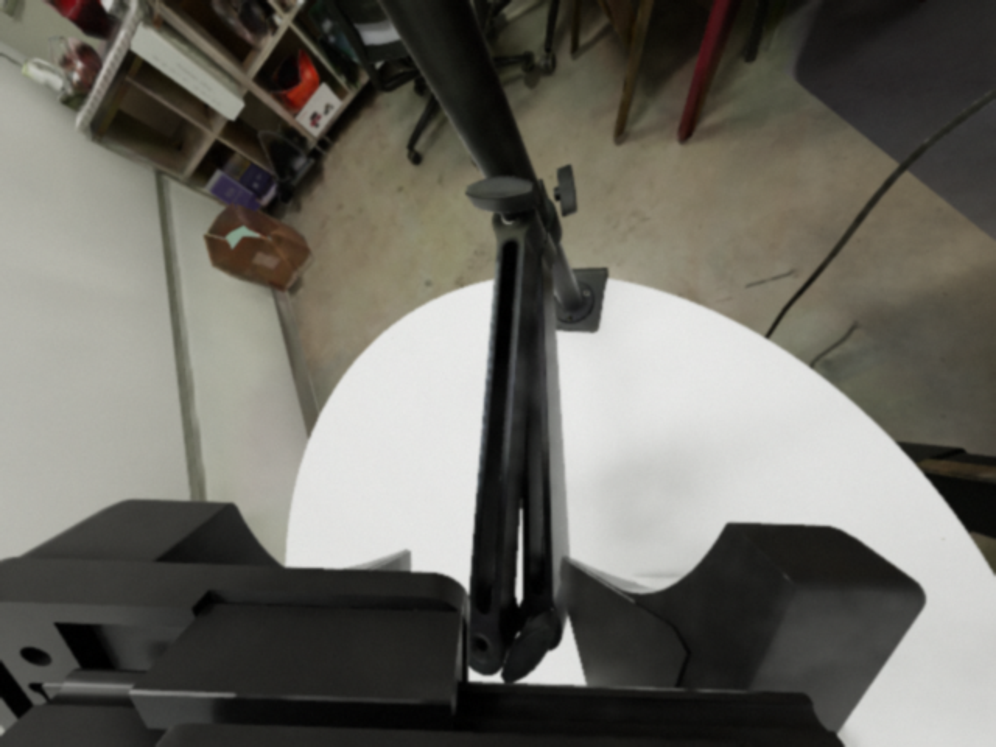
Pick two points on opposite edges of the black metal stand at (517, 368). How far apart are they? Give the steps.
Real size ≈ 23.8 cm
Edges: (516, 177), (519, 679)
Size in the image = √((519 - 516)² + (679 - 177)²) = 502 px
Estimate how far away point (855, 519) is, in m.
0.262
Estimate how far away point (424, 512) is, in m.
0.445
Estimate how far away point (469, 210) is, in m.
1.347
